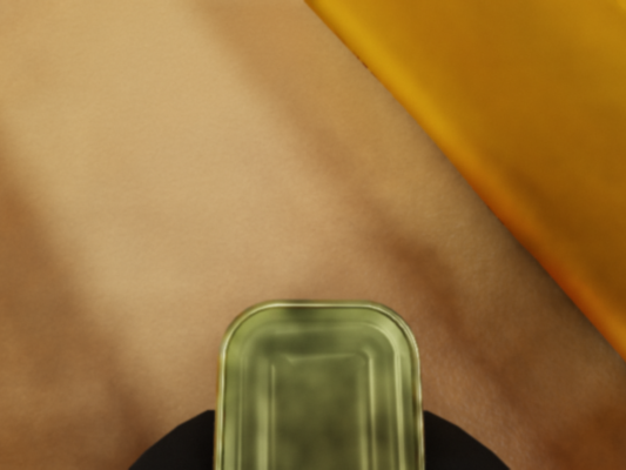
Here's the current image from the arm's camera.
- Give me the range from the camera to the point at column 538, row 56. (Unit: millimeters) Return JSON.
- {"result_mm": 165}
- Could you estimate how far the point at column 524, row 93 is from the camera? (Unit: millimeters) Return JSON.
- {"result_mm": 179}
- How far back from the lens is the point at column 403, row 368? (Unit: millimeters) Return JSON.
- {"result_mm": 143}
